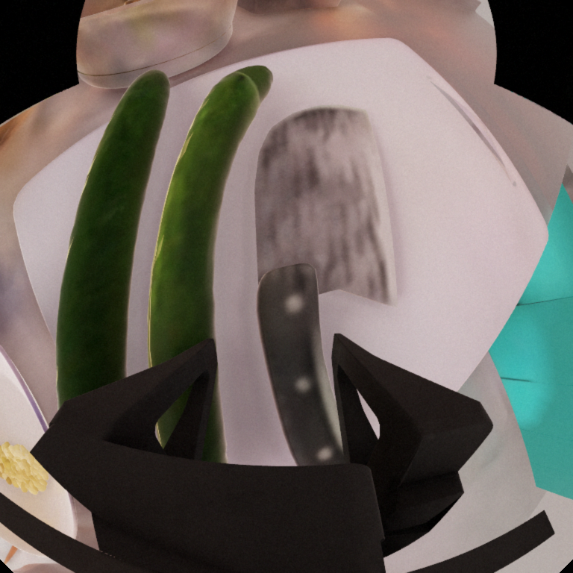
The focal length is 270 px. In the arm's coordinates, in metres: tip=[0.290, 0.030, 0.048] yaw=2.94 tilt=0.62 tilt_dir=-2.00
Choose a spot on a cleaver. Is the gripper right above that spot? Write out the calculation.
Cleaver: pixel (328, 218)
Spot straight below the gripper: (272, 347)
Gap right in the image: about 0.033 m
Gap up in the image: about 0.072 m
Image right, in the arm's axes = (cos(yaw), sin(yaw)) = (cos(2.94), sin(2.94)) = (-0.980, 0.200)
Image up, in the arm's axes = (-sin(yaw), cos(yaw)) = (-0.200, -0.980)
Move = gap right * image right + gap up * image up = 0.033 * (-0.980, 0.200) + 0.072 * (-0.200, -0.980) = (-0.047, -0.064) m
Goal = tip + move = (0.290, 0.030) + (-0.047, -0.064) = (0.243, -0.034) m
Length of the move = sqrt((-0.047)^2 + (-0.064)^2) = 0.079 m
Lined up (within 0.02 m)? 0.079 >= 0.02, so no
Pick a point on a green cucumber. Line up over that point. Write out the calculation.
Green cucumber: pixel (113, 208)
Spot straight below the gripper: (272, 347)
Gap right in the image: about -0.084 m
Gap up in the image: about 0.065 m
Image right, in the arm's axes = (cos(yaw), sin(yaw)) = (cos(2.94), sin(2.94)) = (-0.980, 0.200)
Image up, in the arm's axes = (-sin(yaw), cos(yaw)) = (-0.200, -0.980)
Move = gap right * image right + gap up * image up = -0.084 * (-0.980, 0.200) + 0.065 * (-0.200, -0.980) = (0.069, -0.081) m
Goal = tip + move = (0.290, 0.030) + (0.069, -0.081) = (0.359, -0.051) m
Length of the move = sqrt(0.069^2 + (-0.081)^2) = 0.106 m
Lined up before the move (within 0.02 m)? 0.106 >= 0.02, so no
